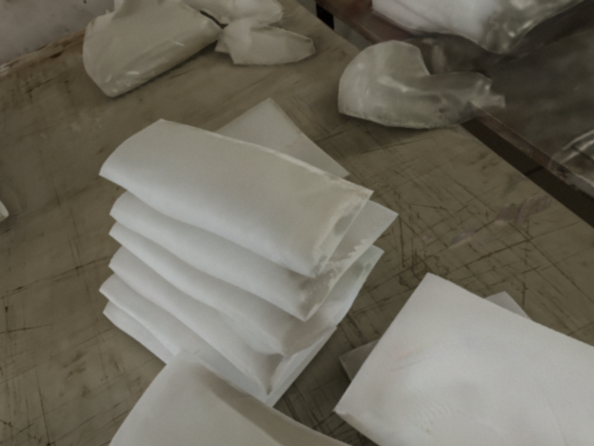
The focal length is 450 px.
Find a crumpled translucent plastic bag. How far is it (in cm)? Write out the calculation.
Position in the image: (383, 82)
Opposite edges: (344, 69), (468, 104)
Size in the image = √((468 - 344)² + (104 - 69)²) = 129 px
True size ≈ 24.6 cm
Distance = focal length · true size / size in the image = 450 · 24.6 / 129 = 85.8 cm
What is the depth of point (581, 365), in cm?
46.6
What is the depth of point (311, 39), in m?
1.123
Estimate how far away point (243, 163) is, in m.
0.537
